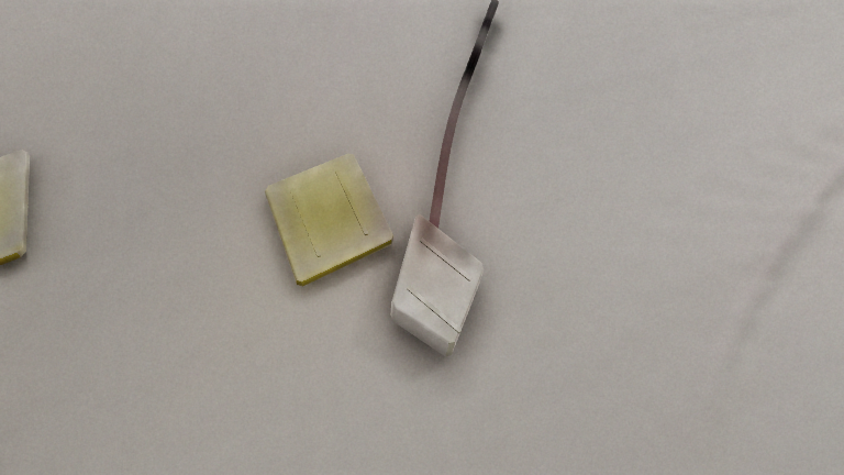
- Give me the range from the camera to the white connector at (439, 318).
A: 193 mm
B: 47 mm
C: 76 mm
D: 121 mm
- D
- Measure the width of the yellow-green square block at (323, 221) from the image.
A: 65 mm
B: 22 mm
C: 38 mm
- B
